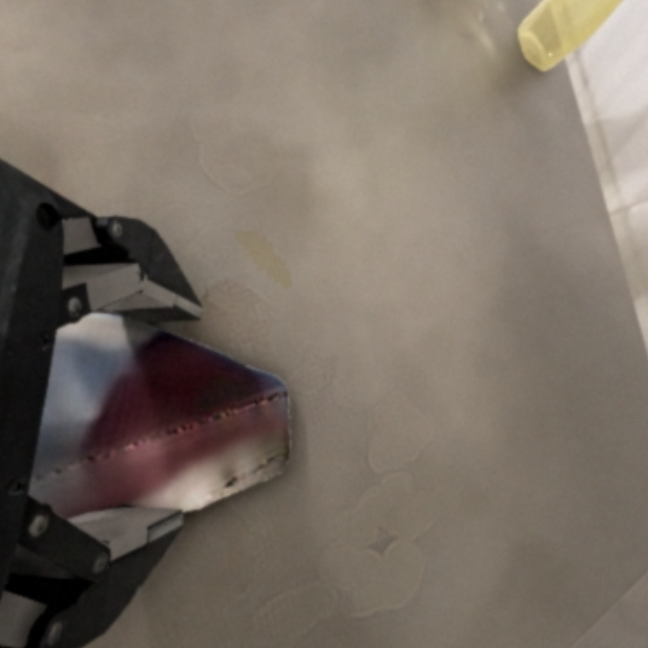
Input: Which of the two, the spot at (382, 127) or the spot at (14, 369), is further from the camera?
Output: The spot at (382, 127).
Input: Is the spot at (520, 647) at less than 4 inches from the camera?
Output: Nope.
Input: the depth at the spot at (99, 416)?
Output: 5.7 inches.
Input: What's the camera's distance to the spot at (11, 233)?
Output: 2.7 inches.
Input: At what distance from the camera does the spot at (631, 553) appear?
Output: 11.4 inches.
